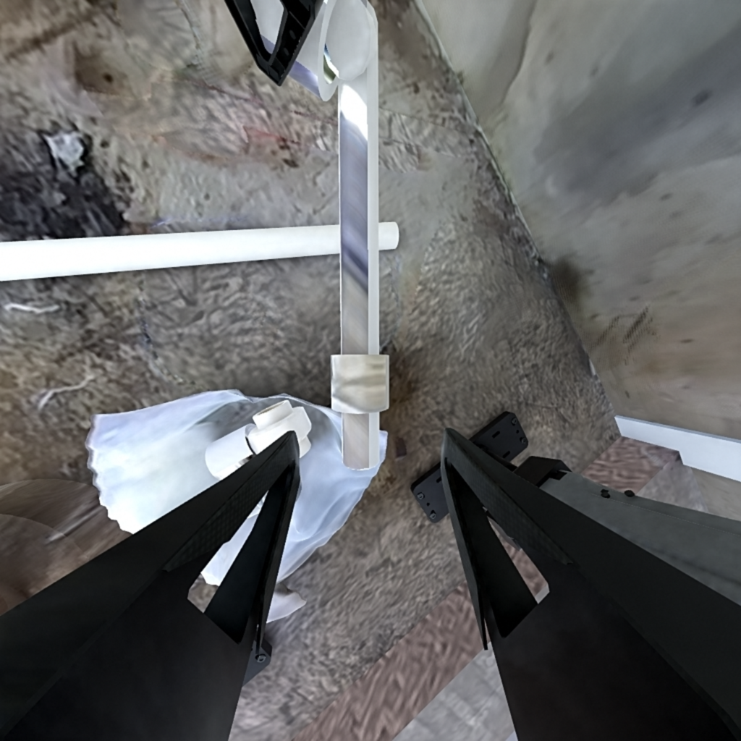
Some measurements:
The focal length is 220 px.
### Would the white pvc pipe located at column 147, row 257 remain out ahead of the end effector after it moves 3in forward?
Yes.

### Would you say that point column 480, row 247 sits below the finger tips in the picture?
No.

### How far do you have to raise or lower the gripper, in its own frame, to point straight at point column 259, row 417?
2.9in down.

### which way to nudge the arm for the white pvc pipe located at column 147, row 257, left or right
Left.

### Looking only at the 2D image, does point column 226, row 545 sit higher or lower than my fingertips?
Lower.

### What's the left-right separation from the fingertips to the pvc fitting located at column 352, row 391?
0.4in left.

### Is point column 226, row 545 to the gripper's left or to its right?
Left.

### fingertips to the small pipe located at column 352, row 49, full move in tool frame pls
0.3in left / 6.8in up / 4.6in forward.

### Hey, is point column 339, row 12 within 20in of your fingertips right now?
Yes.

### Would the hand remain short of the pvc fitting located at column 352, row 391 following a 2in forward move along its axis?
No.

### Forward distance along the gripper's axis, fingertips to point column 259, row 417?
4.0in.

